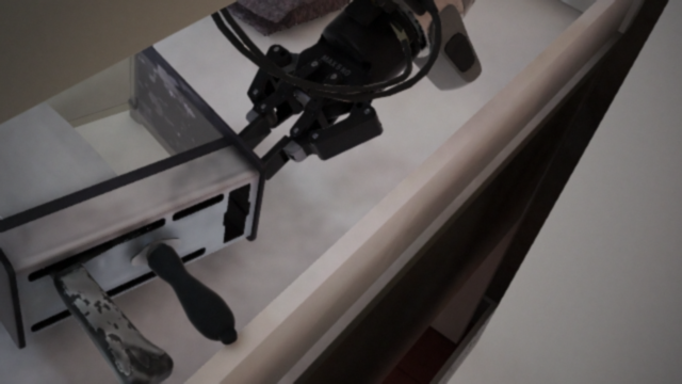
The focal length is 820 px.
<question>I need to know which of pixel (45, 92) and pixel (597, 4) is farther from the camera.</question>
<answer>pixel (597, 4)</answer>
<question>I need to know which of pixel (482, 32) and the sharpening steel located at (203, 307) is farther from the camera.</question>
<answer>pixel (482, 32)</answer>
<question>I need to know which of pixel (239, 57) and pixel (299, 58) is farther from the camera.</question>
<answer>pixel (239, 57)</answer>
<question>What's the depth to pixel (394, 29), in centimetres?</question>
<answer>67.4</answer>
